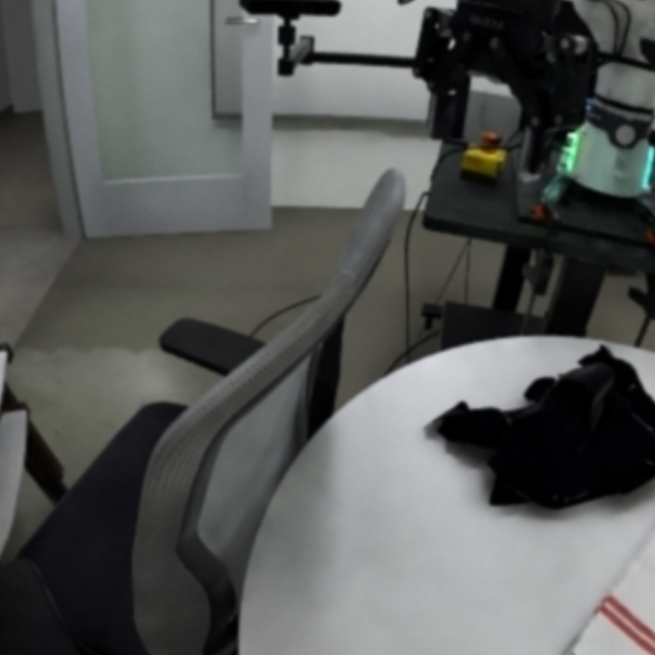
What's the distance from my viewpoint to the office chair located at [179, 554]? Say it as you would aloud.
four hundred nine millimetres

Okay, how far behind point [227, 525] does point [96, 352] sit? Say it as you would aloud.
one thousand two hundred eighty-seven millimetres

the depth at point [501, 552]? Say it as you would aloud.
five hundred forty-eight millimetres

